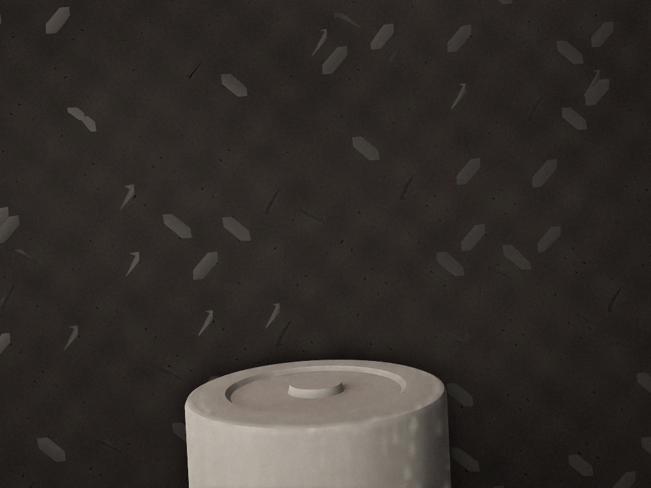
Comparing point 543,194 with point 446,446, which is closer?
point 446,446

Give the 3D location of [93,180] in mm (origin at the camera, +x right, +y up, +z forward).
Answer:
(-41, 11, 110)

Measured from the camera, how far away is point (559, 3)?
110 millimetres

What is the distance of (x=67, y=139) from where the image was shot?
10.9 centimetres

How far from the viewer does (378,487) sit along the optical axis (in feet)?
0.214

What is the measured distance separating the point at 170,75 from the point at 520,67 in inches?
2.45

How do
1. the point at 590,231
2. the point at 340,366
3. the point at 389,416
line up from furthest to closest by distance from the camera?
the point at 590,231 → the point at 340,366 → the point at 389,416

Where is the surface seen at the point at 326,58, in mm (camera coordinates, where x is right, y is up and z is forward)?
(0, 33, 110)

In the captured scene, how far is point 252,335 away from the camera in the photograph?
0.111 meters

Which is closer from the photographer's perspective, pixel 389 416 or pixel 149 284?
pixel 389 416

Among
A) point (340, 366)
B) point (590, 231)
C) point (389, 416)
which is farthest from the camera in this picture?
point (590, 231)

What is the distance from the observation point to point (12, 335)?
0.361ft

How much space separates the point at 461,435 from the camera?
11.2cm

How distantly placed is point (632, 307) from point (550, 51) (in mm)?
48

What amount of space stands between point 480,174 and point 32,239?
0.080 metres

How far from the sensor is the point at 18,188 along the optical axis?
0.109m

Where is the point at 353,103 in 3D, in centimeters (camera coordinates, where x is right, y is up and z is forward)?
(0.5, 2.5, 11.0)

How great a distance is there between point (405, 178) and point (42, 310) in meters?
0.068

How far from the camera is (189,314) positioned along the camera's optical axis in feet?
0.363

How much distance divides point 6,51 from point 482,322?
0.097m

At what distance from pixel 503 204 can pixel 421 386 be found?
0.152 ft

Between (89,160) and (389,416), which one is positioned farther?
(89,160)

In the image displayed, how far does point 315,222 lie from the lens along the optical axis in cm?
11.0
